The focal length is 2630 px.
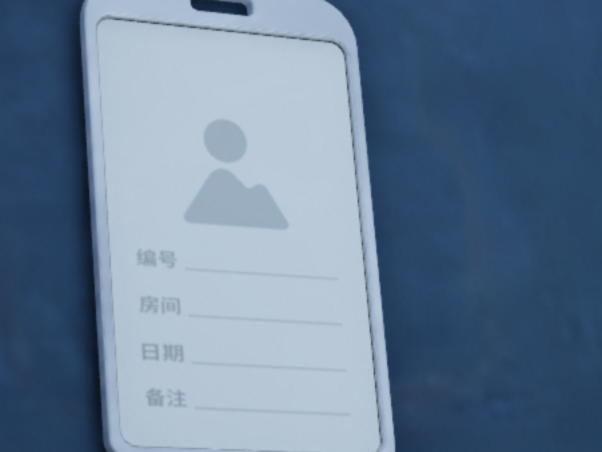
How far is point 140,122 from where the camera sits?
1.607 ft

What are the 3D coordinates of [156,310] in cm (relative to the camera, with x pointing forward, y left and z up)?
(47.8, 2.6, -1.5)

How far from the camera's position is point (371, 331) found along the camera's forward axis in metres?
0.495

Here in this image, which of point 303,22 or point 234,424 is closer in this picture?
point 234,424

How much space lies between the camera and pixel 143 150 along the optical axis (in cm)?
48.8

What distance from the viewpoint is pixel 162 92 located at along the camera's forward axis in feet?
1.620

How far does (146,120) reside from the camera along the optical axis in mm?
490

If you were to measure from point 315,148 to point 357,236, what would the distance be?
1.9cm

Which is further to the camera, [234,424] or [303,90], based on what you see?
[303,90]

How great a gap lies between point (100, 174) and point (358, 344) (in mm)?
58

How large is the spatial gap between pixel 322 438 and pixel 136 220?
2.06 inches

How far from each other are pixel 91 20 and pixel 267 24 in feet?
0.119

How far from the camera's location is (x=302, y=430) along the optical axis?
0.482 m

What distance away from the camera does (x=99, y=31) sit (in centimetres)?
49.3

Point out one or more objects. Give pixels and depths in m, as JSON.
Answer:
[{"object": "white card holder", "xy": [231, 148], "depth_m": 0.496}]

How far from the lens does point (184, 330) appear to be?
0.479 metres

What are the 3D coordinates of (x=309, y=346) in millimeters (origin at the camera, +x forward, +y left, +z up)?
(488, -1, -22)
